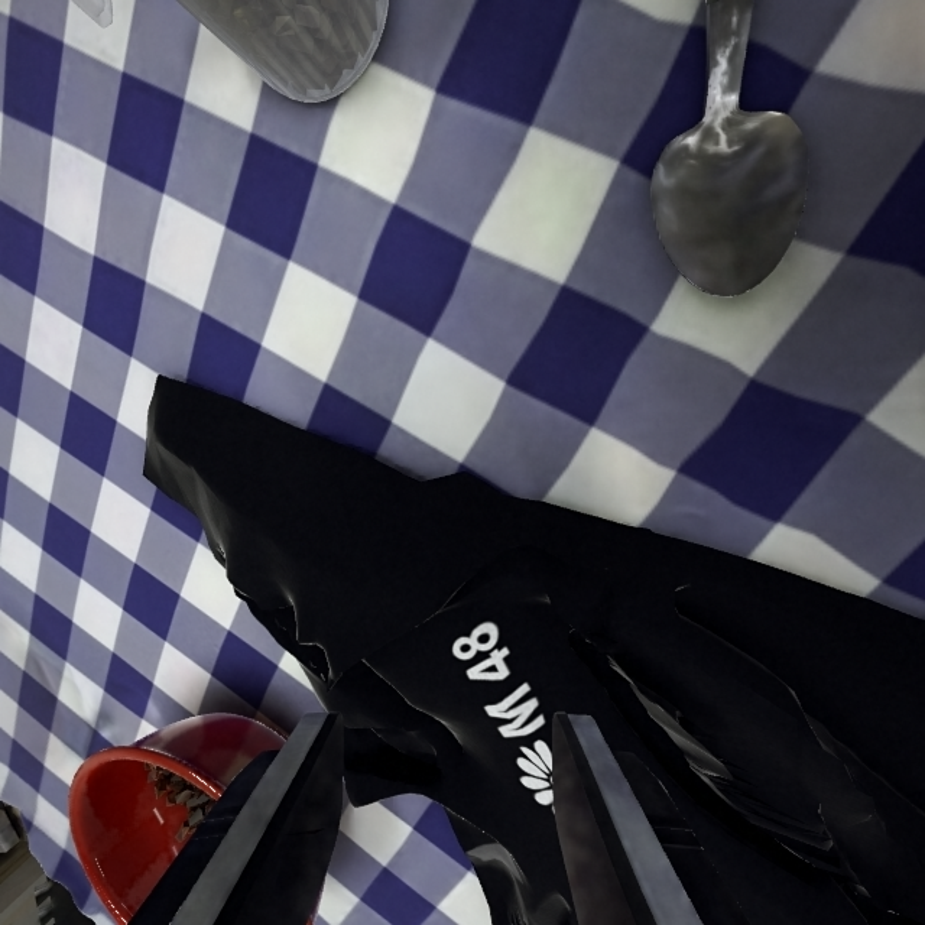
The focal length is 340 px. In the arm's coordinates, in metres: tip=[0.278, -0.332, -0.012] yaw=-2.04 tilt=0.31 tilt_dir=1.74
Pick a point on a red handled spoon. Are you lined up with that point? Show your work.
Red handled spoon: at (724, 204)
Where the gripper would land: (504, 562)
Offset right in the image ≈ 0.070 m
Offset up in the image ≈ 0.134 m
Image right, in the arm's axes = (cos(yaw), sin(yaw)) = (cos(-2.04), sin(-2.04)) = (-0.452, -0.892)
Image up, in the arm's axes = (-sin(yaw), cos(yaw)) = (0.892, -0.452)
Move = offset right × image right + offset up × image up = 0.070 × (-0.452, -0.892) + 0.134 × (0.892, -0.452) = (0.088, -0.123) m
New position = tip + move = (0.278, -0.332) + (0.088, -0.123) = (0.366, -0.455) m
Distance to move = √(0.088² + (-0.123)²) = 0.151 m
Lined up (within 0.02 m)? 0.151 ≥ 0.02, so no
